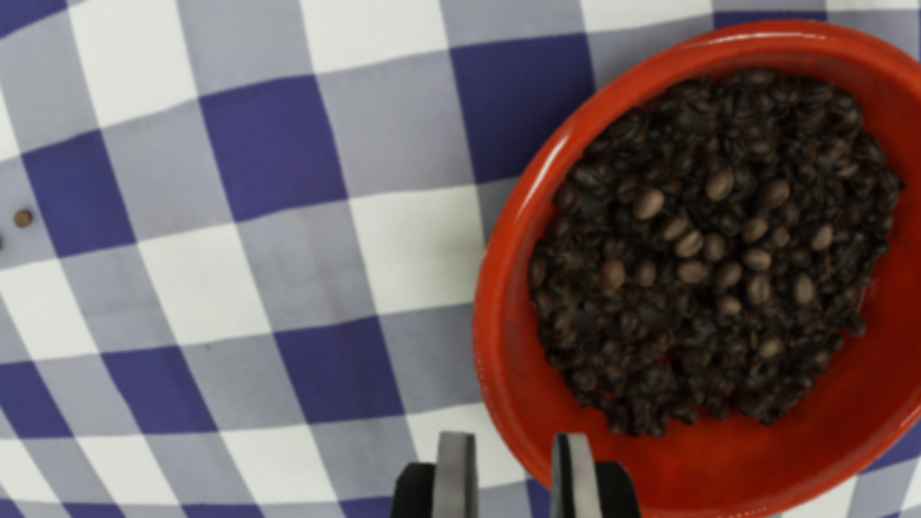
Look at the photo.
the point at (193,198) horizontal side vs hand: Left
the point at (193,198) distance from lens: 19.7 cm
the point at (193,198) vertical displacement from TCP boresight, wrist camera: Up by 2.6 cm
